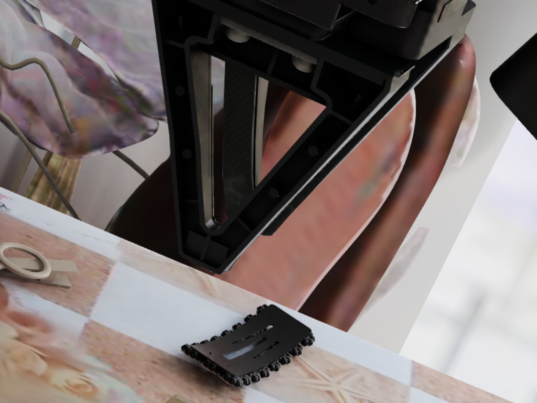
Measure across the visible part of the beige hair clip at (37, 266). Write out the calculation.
Real span ≈ 1.1 cm
Opposite edges: (34, 281), (40, 253)
Apparent span = sqrt((40 - 34)^2 + (281 - 253)^2) = 29 px
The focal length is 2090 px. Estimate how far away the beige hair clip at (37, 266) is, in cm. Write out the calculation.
Distance = focal length * real span / apparent span = 2090 * 1.1 / 29 = 79.3 cm
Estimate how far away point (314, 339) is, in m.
0.852
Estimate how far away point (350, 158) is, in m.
1.140
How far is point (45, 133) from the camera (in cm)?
117.4
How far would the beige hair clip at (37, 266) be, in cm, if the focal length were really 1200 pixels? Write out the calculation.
Distance = focal length * real span / apparent span = 1200 * 1.1 / 29 = 45.5 cm
